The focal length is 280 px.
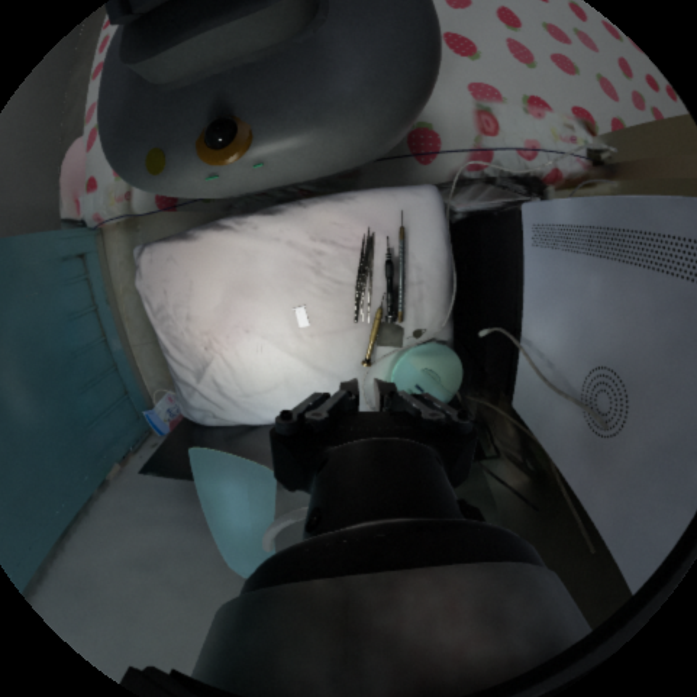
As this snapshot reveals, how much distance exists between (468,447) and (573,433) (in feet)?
0.698

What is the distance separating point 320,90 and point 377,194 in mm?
167

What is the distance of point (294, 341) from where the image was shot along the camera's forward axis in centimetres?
44.4

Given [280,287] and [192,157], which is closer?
[192,157]

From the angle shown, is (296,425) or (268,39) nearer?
(296,425)

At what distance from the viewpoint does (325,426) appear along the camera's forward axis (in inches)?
4.68

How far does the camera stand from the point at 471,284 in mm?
502

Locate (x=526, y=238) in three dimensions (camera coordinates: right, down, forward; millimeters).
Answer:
(207, -126, 268)

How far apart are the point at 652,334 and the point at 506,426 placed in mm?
388

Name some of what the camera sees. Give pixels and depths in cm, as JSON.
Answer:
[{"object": "black screwdriver", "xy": [390, 293], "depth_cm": 39.3}, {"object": "grey metal pry card", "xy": [394, 341], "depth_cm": 43.3}, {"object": "mint green desk lamp", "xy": [242, 509], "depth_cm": 20.1}, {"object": "pillow", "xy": [71, 171], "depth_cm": 45.8}]

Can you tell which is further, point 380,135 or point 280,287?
point 280,287

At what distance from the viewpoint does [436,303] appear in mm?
407

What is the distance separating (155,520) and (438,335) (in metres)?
0.733

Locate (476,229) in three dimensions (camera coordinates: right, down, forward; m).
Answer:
(0.224, -0.206, 0.434)

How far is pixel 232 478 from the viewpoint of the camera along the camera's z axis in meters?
0.209

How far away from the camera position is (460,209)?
0.370m

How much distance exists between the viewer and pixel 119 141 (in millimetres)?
227

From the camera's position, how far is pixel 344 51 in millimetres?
188
